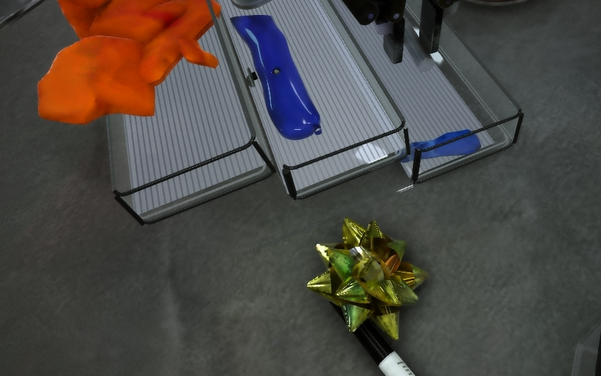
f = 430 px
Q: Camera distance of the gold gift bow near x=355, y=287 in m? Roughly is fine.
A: 0.22 metres
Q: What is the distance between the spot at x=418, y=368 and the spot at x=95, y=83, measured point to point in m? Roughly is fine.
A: 0.23 metres
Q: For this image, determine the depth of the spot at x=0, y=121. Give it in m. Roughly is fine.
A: 0.41 metres
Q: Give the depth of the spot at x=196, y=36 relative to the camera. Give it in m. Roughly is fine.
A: 0.27 metres
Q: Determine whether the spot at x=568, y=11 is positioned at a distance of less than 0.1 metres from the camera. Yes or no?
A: no
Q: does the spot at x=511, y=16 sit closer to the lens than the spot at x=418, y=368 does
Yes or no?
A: no
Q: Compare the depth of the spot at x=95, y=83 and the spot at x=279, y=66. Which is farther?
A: the spot at x=279, y=66
